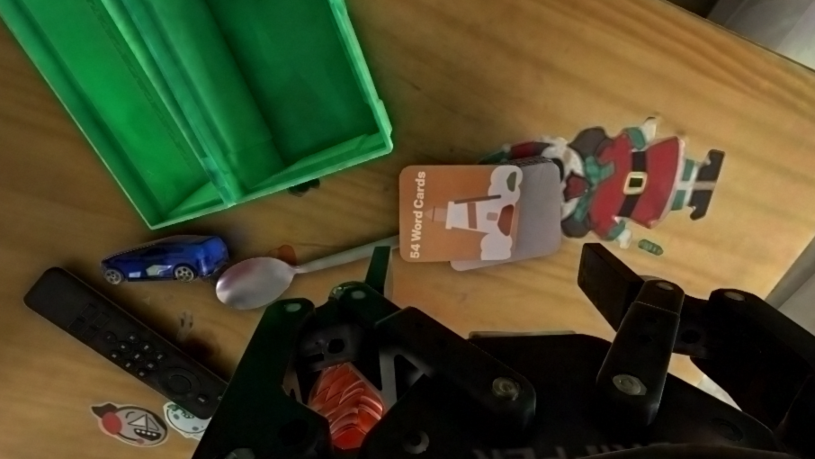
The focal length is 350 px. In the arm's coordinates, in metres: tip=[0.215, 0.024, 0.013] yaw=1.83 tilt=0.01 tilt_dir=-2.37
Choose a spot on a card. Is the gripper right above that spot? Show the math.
Card: at (477, 194)
Going straight down, the gripper lands at: (471, 224)
Offset right in the picture ≈ 0.002 m
Offset up in the picture ≈ 0.017 m
Picture right, in the arm's axes = (cos(yaw), sin(yaw)) = (cos(1.83), sin(1.83)) = (-0.256, 0.967)
Picture up, in the arm's axes = (-sin(yaw), cos(yaw)) = (-0.967, -0.256)
Move = offset right × picture right + offset up × picture up = 0.002 × (-0.256, 0.967) + 0.017 × (-0.967, -0.256) = (-0.017, -0.002) m
Target = tip + move = (0.215, 0.024) + (-0.017, -0.002) = (0.198, 0.022) m
Length of the move = √((-0.017)² + (-0.002)²) = 0.017 m
Lined up (within 0.02 m)? 0.017 < 0.02, so yes
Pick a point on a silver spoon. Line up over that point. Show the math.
Silver spoon: at (240, 289)
Going straight down, the gripper lands at: (471, 224)
Offset right in the picture ≈ -0.156 m
Offset up in the picture ≈ -0.054 m
Picture right, in the arm's axes = (cos(yaw), sin(yaw)) = (cos(1.83), sin(1.83)) = (-0.256, 0.967)
Picture up, in the arm's axes = (-sin(yaw), cos(yaw)) = (-0.967, -0.256)
Move = offset right × picture right + offset up × picture up = -0.156 × (-0.256, 0.967) + (-0.054) × (-0.967, -0.256) = (0.092, -0.137) m
Target = tip + move = (0.215, 0.024) + (0.092, -0.137) = (0.307, -0.113) m
Length of the move = √(0.092² + (-0.137)²) = 0.165 m
Lined up already (within 0.02 m)? 0.165 ≥ 0.02, so no
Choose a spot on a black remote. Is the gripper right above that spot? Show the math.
Black remote: at (54, 306)
Going straight down, the gripper lands at: (471, 224)
Offset right in the picture ≈ -0.283 m
Offset up in the picture ≈ -0.064 m
Picture right, in the arm's axes = (cos(yaw), sin(yaw)) = (cos(1.83), sin(1.83)) = (-0.256, 0.967)
Picture up, in the arm's axes = (-sin(yaw), cos(yaw)) = (-0.967, -0.256)
Move = offset right × picture right + offset up × picture up = -0.283 × (-0.256, 0.967) + (-0.064) × (-0.967, -0.256) = (0.134, -0.257) m
Target = tip + move = (0.215, 0.024) + (0.134, -0.257) = (0.349, -0.233) m
Length of the move = √(0.134² + (-0.257)²) = 0.290 m
Lined up (within 0.02 m)? 0.290 ≥ 0.02, so no
